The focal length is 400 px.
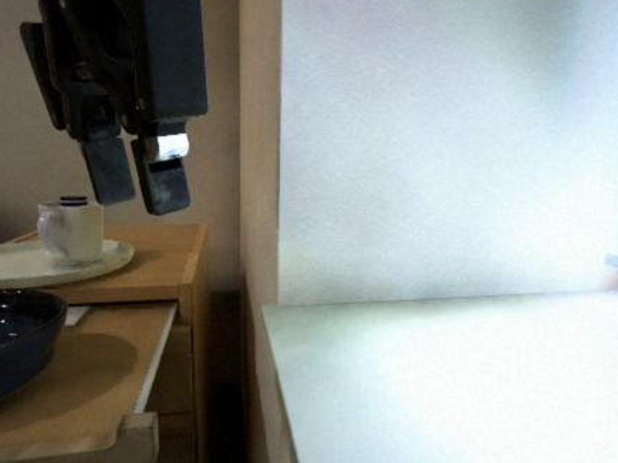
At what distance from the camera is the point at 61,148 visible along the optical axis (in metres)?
1.195

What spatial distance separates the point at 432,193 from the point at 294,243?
0.154 meters

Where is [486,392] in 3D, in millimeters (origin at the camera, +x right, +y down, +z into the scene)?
(118, 107, 256)

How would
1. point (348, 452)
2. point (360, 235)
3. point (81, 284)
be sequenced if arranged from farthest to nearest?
point (81, 284), point (360, 235), point (348, 452)

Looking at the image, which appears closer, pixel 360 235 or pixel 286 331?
pixel 286 331

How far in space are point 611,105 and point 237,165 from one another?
1041 millimetres

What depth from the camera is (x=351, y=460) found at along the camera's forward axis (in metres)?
0.195

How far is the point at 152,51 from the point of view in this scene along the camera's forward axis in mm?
154

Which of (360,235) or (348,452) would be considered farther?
(360,235)

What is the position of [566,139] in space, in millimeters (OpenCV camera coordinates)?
(288, -101, 434)

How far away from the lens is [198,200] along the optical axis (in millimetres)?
1300

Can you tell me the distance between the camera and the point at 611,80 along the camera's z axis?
43.2 cm

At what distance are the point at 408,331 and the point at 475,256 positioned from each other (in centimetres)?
14.6

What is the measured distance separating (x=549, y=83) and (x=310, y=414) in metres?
0.413

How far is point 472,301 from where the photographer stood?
1.403 feet

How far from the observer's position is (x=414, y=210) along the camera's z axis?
0.412m

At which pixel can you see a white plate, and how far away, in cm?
[7, 263], 66.3 cm

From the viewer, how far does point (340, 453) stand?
0.656ft

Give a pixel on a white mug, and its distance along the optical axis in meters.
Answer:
(58, 223), 0.635 meters
